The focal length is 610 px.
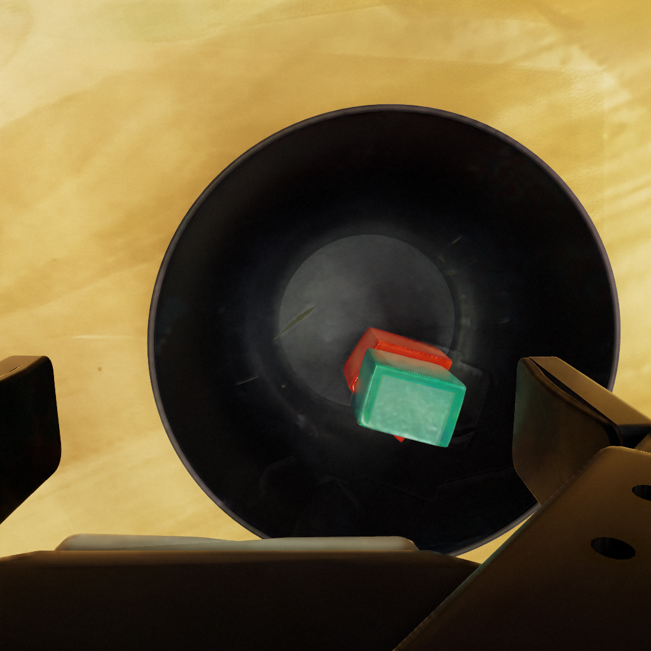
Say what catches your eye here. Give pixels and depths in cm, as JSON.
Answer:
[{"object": "red block", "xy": [421, 348], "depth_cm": 25.5}, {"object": "green block", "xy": [404, 403], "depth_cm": 21.1}]

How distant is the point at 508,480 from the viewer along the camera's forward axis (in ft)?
0.82

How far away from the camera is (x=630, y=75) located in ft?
0.89

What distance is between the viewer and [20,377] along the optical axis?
9.7cm

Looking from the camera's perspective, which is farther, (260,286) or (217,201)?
(260,286)

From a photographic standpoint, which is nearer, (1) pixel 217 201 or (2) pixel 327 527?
(1) pixel 217 201

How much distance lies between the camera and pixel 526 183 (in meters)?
0.23

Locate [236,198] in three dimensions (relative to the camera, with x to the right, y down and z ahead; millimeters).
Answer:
(-34, -48, 232)

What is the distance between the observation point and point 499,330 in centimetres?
27.8

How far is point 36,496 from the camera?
0.957ft

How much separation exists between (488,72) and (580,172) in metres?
0.06

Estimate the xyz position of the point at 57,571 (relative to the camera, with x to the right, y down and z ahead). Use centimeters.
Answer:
(-2.0, 1.8, 4.4)

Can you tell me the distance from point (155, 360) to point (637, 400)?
9.08 inches

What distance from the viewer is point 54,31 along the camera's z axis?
0.842 feet

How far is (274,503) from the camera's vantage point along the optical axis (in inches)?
9.75

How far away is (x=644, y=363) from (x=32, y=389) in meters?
0.28

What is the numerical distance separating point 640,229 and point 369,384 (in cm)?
16.5

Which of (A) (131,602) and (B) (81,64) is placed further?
(B) (81,64)
